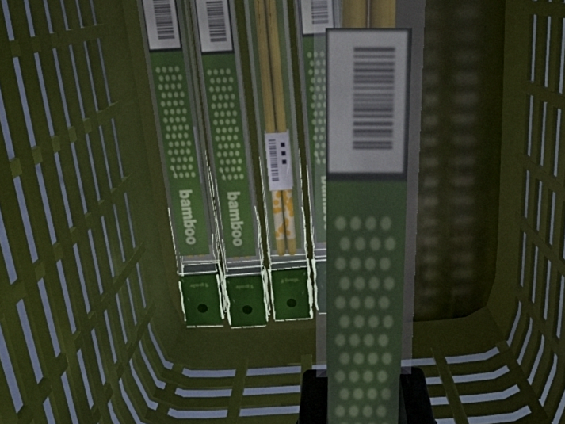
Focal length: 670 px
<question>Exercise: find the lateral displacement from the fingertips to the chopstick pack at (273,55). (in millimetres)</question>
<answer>43 mm left</answer>
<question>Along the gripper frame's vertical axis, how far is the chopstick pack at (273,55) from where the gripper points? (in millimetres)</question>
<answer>69 mm up</answer>
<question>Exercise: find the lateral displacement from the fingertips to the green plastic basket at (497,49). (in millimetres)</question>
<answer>90 mm right</answer>
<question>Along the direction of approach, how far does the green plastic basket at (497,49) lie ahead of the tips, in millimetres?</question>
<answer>Around 255 mm</answer>
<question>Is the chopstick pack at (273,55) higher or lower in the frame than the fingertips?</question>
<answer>Higher</answer>
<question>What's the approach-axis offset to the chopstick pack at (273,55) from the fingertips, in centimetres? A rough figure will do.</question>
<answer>Around 23 cm</answer>
